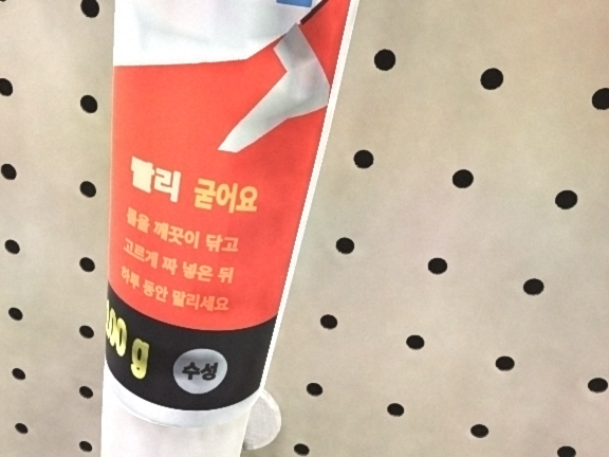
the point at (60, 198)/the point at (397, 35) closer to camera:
the point at (397, 35)
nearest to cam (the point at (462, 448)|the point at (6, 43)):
the point at (6, 43)
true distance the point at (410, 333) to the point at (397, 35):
9.4 centimeters
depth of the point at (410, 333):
20.5 centimeters
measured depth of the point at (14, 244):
27.4 centimeters
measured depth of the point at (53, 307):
22.5 centimeters
